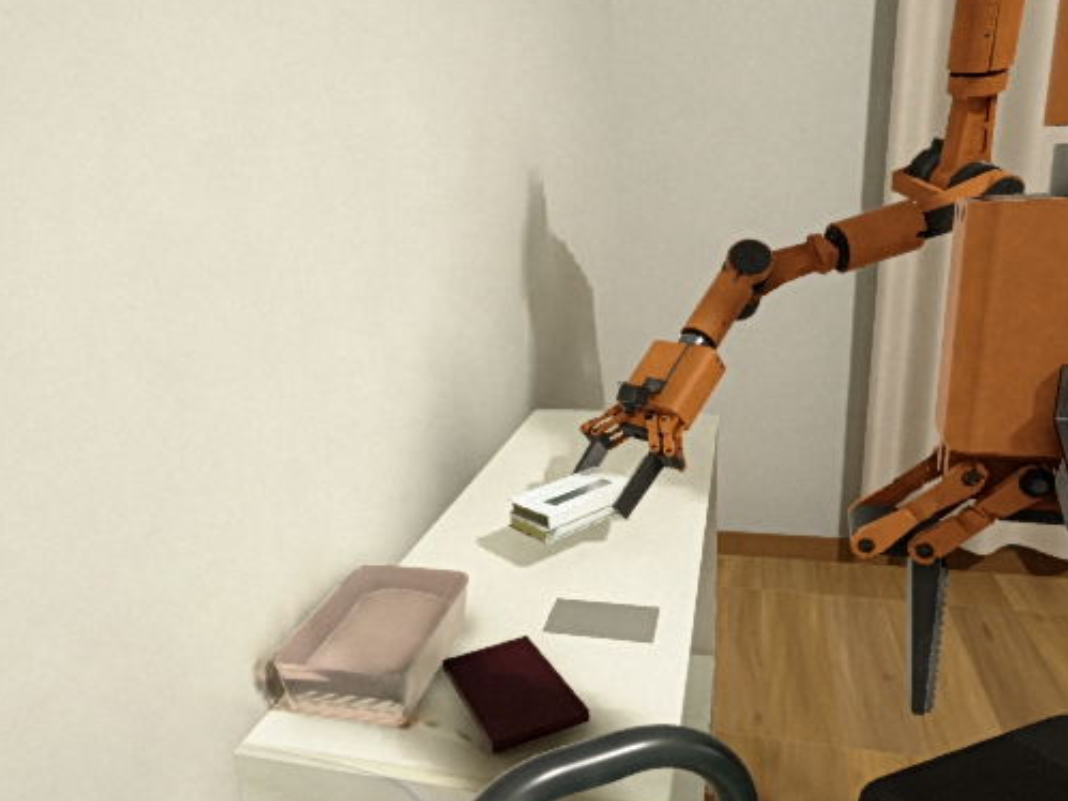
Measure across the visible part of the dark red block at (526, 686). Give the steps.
Actual size ~ 7.4 cm
Edges: (466, 708), (560, 675)
Size in the image = sqrt((560 - 466)**2 + (708 - 675)**2) = 100 px
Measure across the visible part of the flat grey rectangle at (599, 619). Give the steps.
Actual size ~ 9.1 cm
Edges: (547, 614), (656, 625)
Size in the image = sqrt((656 - 547)**2 + (625 - 614)**2) = 110 px
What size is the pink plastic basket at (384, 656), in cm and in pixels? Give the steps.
Actual size ~ 12.2 cm
Edges: (291, 635), (449, 650)
Size in the image = sqrt((449 - 291)**2 + (650 - 635)**2) = 159 px
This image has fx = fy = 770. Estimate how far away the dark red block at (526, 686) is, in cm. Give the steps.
Depth = focal length * actual size / size in the image = 770 * 7.4 / 100 = 57.0 cm
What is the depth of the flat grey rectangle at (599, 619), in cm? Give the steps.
Depth = focal length * actual size / size in the image = 770 * 9.1 / 110 = 63.7 cm
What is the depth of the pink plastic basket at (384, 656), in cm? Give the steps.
Depth = focal length * actual size / size in the image = 770 * 12.2 / 159 = 59.1 cm
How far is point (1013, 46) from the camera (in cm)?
83.1
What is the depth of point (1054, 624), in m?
1.766
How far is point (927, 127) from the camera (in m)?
1.707
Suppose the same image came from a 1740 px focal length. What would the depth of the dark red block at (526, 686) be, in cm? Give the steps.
Depth = focal length * actual size / size in the image = 1740 * 7.4 / 100 = 128.8 cm
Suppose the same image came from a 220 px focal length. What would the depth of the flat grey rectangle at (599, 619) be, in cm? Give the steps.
Depth = focal length * actual size / size in the image = 220 * 9.1 / 110 = 18.2 cm
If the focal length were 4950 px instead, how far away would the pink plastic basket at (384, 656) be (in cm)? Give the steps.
Depth = focal length * actual size / size in the image = 4950 * 12.2 / 159 = 379.8 cm
